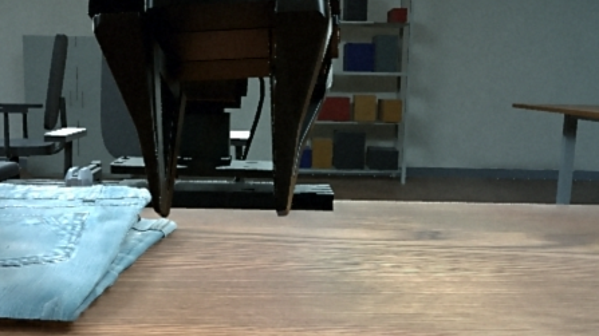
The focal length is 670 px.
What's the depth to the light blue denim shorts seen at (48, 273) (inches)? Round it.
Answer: 17 inches.
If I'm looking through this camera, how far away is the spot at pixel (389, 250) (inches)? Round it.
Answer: 23 inches.
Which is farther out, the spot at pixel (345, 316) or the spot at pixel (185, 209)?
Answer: The spot at pixel (185, 209).
